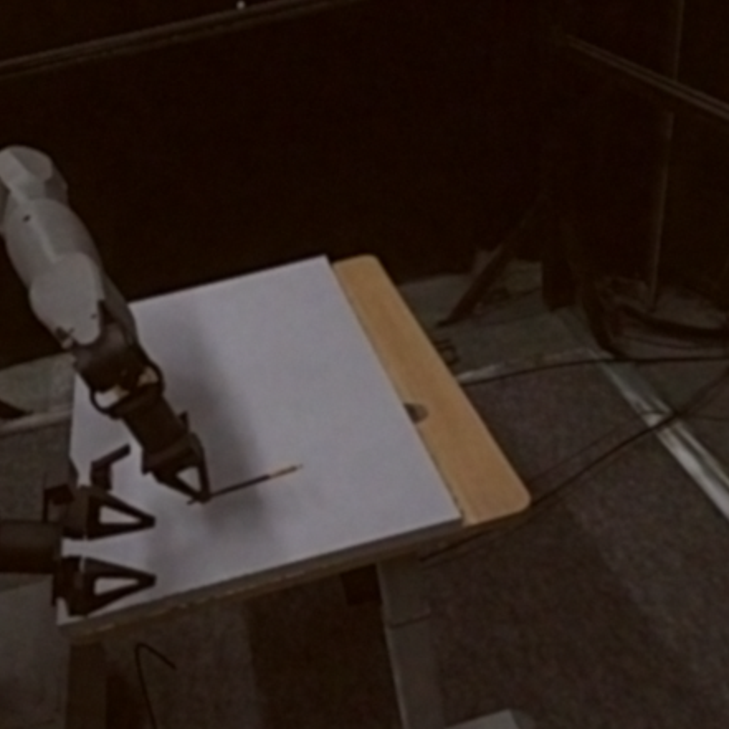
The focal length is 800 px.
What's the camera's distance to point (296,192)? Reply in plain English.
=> In this image, the depth of point (296,192) is roughly 2.48 metres.
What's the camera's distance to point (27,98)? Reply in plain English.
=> In this image, the depth of point (27,98) is roughly 2.22 metres.
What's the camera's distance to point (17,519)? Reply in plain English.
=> In this image, the depth of point (17,519) is roughly 0.78 metres.
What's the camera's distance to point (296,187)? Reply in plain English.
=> In this image, the depth of point (296,187) is roughly 2.47 metres.
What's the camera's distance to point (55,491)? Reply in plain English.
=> In this image, the depth of point (55,491) is roughly 0.74 metres.
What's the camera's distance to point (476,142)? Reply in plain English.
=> In this image, the depth of point (476,142) is roughly 2.36 metres.
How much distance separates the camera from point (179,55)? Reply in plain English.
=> Along the camera's viewing axis, point (179,55) is 2.24 metres out.
